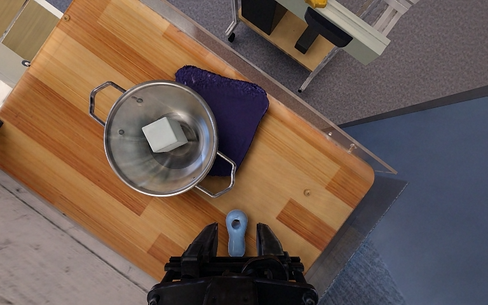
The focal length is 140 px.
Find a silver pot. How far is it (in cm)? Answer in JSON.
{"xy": [125, 161], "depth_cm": 13.1}
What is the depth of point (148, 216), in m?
0.166
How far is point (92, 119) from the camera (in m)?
0.164
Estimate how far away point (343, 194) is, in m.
0.163
